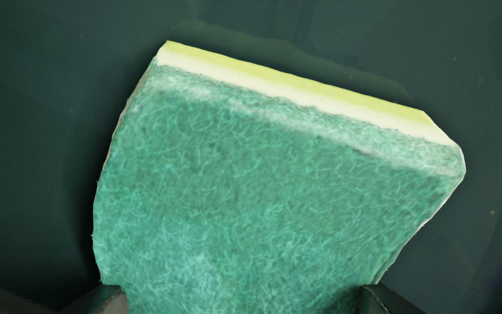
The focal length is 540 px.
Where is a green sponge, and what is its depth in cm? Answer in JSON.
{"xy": [253, 223], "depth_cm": 11.1}
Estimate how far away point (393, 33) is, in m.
0.127
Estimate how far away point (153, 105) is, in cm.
10.1
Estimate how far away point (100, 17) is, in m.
0.127
